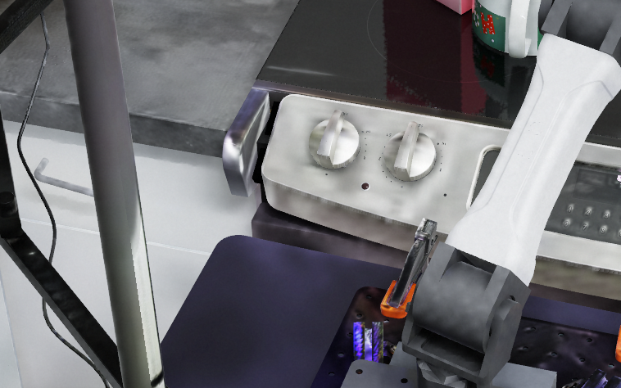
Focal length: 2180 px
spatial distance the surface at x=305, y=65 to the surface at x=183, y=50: 0.14 meters
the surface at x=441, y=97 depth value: 2.21 meters
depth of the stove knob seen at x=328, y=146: 2.15 meters
